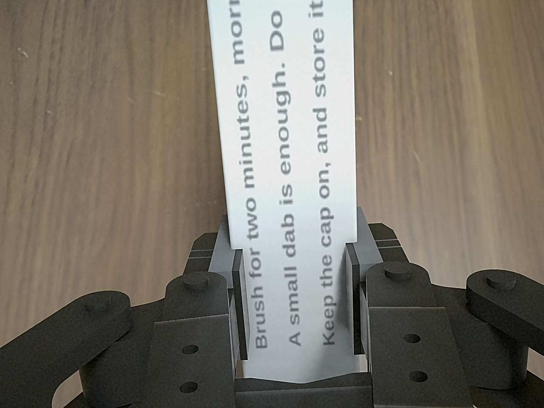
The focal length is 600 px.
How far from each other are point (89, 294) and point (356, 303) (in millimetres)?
55

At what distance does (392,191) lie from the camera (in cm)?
30.6

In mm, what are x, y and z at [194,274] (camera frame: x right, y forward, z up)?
(-15, 120, -14)

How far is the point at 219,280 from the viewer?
0.12m

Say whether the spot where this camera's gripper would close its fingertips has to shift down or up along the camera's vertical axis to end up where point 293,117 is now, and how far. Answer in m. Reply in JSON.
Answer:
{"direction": "up", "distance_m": 0.031}

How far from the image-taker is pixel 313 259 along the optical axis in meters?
0.14

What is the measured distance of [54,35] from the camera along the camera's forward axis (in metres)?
0.34

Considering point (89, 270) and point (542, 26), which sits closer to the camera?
point (89, 270)

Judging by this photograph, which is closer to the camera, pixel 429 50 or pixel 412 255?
pixel 412 255

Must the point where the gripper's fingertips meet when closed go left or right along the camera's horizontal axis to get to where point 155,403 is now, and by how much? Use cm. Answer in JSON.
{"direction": "left", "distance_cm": 2.1}

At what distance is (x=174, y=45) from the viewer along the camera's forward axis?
0.34 metres

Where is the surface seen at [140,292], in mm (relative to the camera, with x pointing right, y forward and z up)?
(-63, 292, -43)

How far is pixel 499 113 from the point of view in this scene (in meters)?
0.32

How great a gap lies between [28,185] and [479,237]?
9.07 inches

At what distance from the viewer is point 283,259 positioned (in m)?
0.14

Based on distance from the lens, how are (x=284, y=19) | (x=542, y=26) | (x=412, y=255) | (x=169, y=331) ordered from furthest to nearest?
1. (x=542, y=26)
2. (x=412, y=255)
3. (x=284, y=19)
4. (x=169, y=331)

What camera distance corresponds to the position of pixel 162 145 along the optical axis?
1.046 feet

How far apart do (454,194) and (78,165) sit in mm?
194

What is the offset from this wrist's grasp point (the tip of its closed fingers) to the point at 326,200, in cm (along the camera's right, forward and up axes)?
(0.6, -2.5, 1.4)

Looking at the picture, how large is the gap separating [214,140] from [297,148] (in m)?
0.20

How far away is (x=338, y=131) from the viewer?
0.13 meters

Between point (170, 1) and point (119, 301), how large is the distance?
0.898 feet

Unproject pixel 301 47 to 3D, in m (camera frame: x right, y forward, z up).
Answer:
(0.006, 0.121, 0.031)

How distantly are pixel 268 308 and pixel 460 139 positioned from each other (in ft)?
0.68

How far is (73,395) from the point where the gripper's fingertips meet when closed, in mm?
170

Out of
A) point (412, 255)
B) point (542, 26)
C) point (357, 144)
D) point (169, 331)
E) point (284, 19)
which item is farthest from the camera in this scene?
point (542, 26)

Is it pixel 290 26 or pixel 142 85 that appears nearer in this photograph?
pixel 290 26
